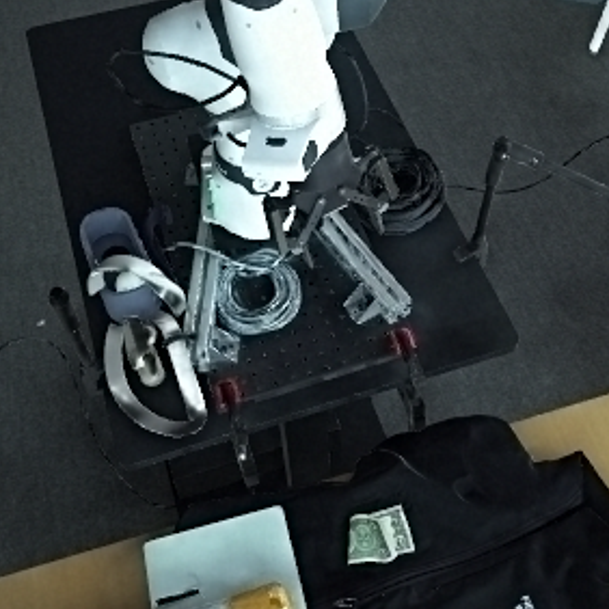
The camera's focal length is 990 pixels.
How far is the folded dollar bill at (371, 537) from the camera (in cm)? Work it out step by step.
Physical size ~ 8.6 cm
Edge pixels: (349, 542), (410, 529)
Size in the image = sqrt((410 - 349)**2 + (542 - 529)**2) = 62 px
Depth = focal length * physical size / size in the image = 990 * 8.6 / 62 = 137.3 cm
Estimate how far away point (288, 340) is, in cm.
146.0
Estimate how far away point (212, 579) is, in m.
1.348
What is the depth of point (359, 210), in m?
1.608
